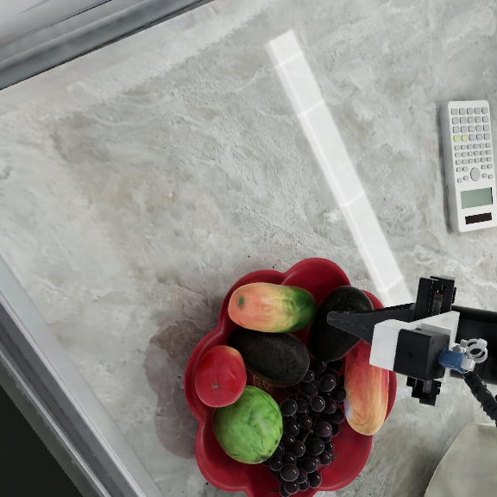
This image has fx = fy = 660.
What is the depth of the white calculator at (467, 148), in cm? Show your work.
True span ≈ 16.6 cm
Edges: (463, 101), (475, 230)
Span in the image = √((475 − 463)² + (230 − 101)²) = 130 px
Depth = focal length × true span / span in the image = 660 × 16.6 / 130 = 84.3 cm
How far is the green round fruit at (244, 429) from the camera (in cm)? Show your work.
True span ≈ 6.5 cm
Edges: (221, 447), (278, 406)
Span in the image = √((278 − 221)² + (447 − 406)²) = 70 px
Depth = focal length × true span / span in the image = 660 × 6.5 / 70 = 61.3 cm
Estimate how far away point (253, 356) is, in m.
0.632
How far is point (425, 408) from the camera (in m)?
0.828
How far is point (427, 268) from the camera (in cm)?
82.5
